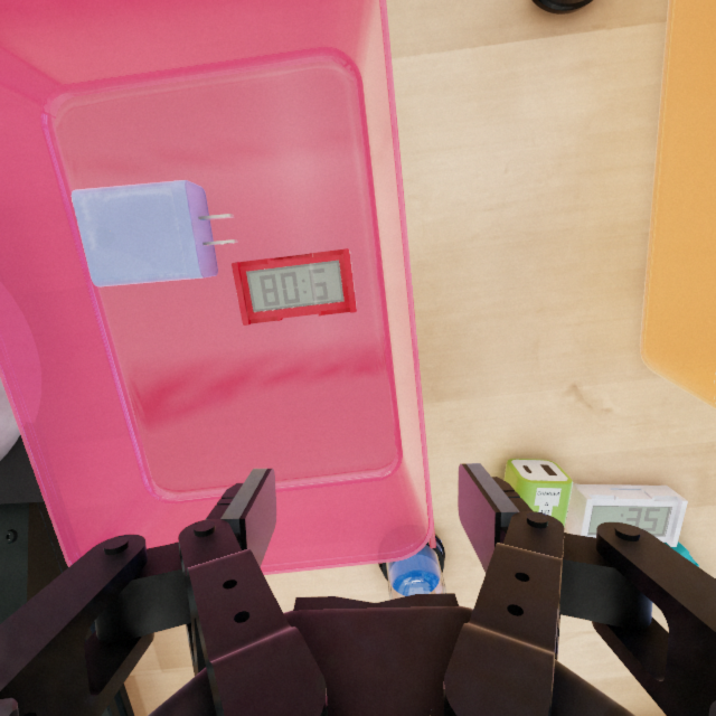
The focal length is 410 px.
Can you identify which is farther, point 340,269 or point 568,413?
point 568,413

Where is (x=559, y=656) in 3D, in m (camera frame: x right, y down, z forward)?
(0.150, 0.221, 0.302)

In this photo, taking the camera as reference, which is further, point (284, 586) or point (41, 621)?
point (284, 586)

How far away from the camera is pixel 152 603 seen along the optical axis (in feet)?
0.30

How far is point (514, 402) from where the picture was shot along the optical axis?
253 millimetres

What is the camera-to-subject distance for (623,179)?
221mm

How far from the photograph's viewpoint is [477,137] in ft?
0.71

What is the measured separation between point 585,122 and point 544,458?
0.20 m

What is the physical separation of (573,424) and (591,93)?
7.31 inches

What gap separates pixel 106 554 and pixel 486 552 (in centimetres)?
9.7

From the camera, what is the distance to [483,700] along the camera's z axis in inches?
1.89

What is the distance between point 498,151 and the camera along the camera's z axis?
218 mm

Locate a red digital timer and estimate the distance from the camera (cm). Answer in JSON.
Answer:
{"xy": [282, 295], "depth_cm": 21.9}

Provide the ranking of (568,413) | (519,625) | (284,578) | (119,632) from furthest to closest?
(284,578)
(568,413)
(119,632)
(519,625)

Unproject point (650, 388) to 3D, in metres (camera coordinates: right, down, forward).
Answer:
(0.180, 0.019, 0.250)

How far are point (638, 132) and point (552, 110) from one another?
0.05 metres

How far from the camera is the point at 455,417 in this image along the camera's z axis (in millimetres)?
255

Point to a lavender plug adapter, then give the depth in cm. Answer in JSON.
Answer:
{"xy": [113, 245], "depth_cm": 20.0}

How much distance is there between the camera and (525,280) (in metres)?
0.23
